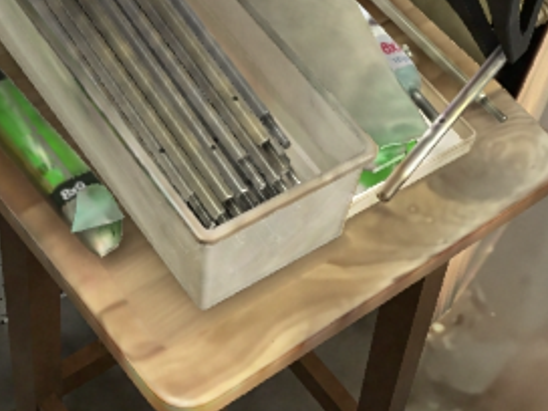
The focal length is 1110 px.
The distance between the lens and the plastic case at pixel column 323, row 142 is 62 centimeters.
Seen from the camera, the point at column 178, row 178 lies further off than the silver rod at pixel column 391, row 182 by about 9 centimeters.
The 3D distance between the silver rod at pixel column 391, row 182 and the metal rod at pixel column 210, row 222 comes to 12 centimeters.
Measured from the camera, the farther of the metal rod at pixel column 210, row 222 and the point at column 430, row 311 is the point at column 430, row 311.
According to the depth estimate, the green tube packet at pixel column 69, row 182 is 63 centimeters from the camera.
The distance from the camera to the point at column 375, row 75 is 67 centimeters.
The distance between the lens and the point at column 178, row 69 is 66 centimeters.
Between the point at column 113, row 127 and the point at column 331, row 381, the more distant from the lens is the point at column 331, row 381.
